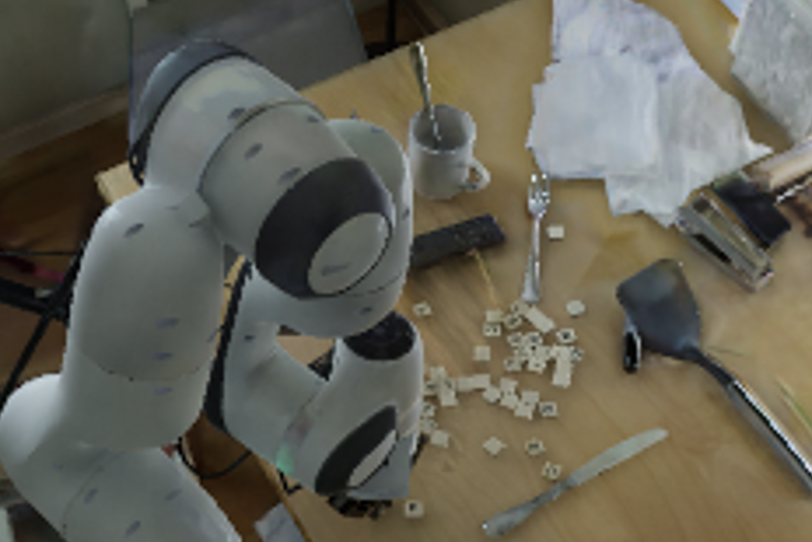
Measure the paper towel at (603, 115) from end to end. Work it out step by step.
True size ~ 16.3 cm
Opposite edges: (532, 115), (658, 115)
Apparent size = 658 - 532 = 126 px
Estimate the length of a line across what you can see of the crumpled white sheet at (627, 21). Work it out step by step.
True size ~ 17.4 cm
Opposite edges: (553, 8), (678, 30)
Apparent size = sqrt((678 - 553)**2 + (30 - 8)**2) = 127 px
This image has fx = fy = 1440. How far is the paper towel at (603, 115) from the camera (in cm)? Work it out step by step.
Depth = focal length * true size / apparent size = 1440 * 16.3 / 126 = 186.3 cm
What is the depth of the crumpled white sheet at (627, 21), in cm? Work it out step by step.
Depth = focal length * true size / apparent size = 1440 * 17.4 / 127 = 197.3 cm
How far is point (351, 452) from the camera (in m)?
1.316
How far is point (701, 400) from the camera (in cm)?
170.3
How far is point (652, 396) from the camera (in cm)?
170.9
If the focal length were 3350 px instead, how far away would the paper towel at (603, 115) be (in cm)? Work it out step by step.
Depth = focal length * true size / apparent size = 3350 * 16.3 / 126 = 433.4 cm
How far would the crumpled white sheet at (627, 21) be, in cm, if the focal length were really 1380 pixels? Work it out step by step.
Depth = focal length * true size / apparent size = 1380 * 17.4 / 127 = 189.1 cm
